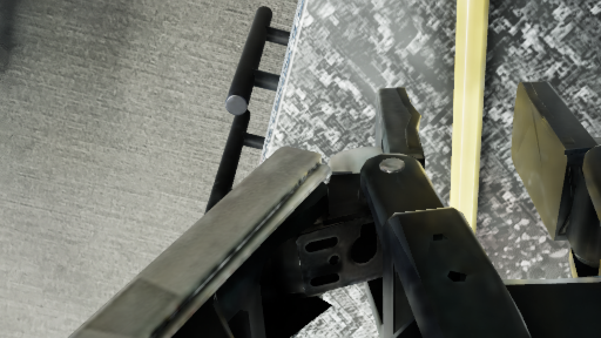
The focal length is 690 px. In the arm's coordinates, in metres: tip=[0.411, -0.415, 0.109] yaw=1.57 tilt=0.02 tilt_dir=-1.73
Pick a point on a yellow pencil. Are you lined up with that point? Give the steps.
Yellow pencil: pixel (472, 115)
Going straight down, the gripper lands at: (443, 74)
Error right in the picture ≈ 0.007 m
Error up in the picture ≈ -0.009 m
Picture right, in the arm's axes = (cos(yaw), sin(yaw)) = (cos(1.57), sin(1.57)) = (0.001, 1.000)
Picture up, in the arm's axes = (-sin(yaw), cos(yaw)) = (-1.000, 0.001)
Move = error right × picture right + error up × picture up = 0.007 × (0.001, 1.000) + (-0.009) × (-1.000, 0.001) = (0.009, 0.007) m
Goal = tip + move = (0.411, -0.415) + (0.009, 0.007) = (0.420, -0.408) m
Distance to move = √(0.009² + 0.007²) = 0.011 m
Lined up (within 0.02 m)? 0.011 < 0.02, so yes
